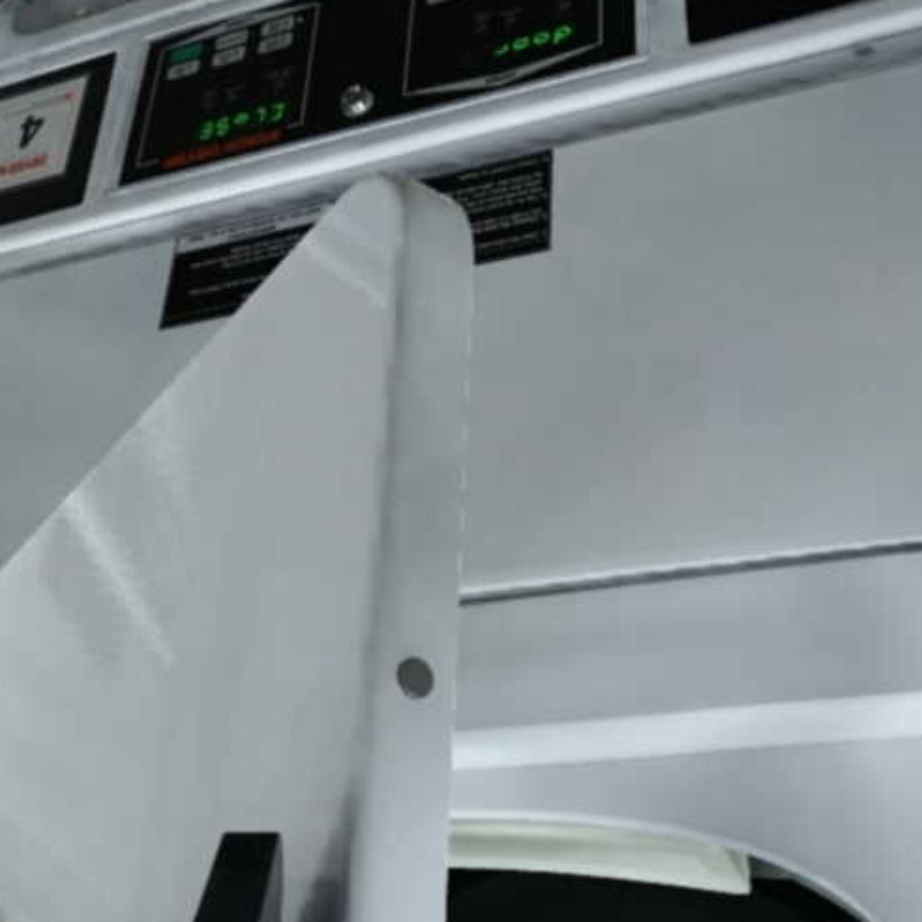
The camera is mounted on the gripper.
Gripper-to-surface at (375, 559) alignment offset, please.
0.030m to the left; 0.041m up.

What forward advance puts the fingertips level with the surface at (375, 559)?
0.011m.

